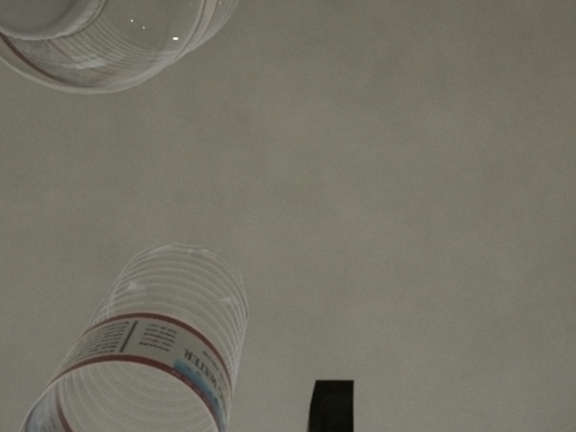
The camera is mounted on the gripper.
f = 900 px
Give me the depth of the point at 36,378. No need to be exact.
0.43 meters.
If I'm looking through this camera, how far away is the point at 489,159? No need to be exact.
0.40 meters.
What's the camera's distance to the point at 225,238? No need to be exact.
0.41 meters.
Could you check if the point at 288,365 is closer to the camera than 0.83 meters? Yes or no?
Yes.
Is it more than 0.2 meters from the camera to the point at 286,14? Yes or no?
Yes.
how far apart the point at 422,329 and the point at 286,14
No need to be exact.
0.16 meters.
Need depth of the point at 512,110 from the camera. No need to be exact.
0.39 meters.
